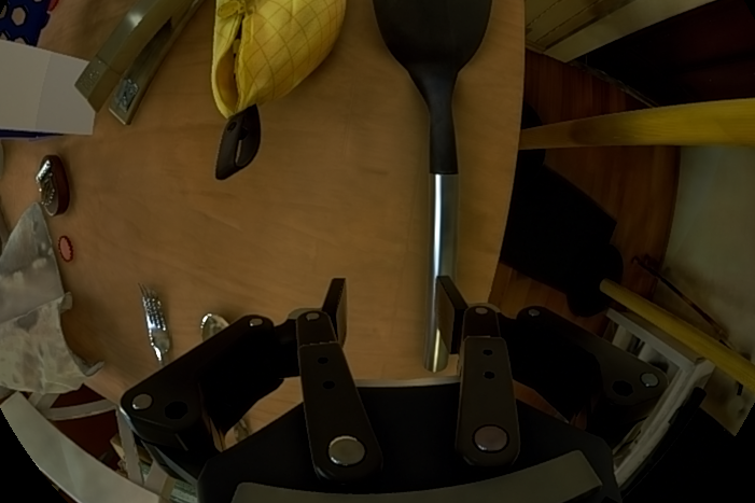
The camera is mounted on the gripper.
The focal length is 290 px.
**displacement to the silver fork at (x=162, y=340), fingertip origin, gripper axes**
left by 0.220 meters, down by 0.099 meters, forward by 0.062 meters

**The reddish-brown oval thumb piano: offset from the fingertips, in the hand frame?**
left by 0.356 meters, up by 0.083 meters, forward by 0.047 meters

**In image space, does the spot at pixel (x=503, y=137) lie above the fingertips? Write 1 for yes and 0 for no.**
1

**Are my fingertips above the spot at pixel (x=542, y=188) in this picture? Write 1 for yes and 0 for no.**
0

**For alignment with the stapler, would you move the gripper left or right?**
left

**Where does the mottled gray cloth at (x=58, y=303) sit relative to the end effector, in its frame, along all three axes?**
left by 0.350 meters, down by 0.062 meters, forward by 0.019 meters

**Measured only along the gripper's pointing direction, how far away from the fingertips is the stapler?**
0.025 meters

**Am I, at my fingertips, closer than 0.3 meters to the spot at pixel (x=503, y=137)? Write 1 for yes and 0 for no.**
1

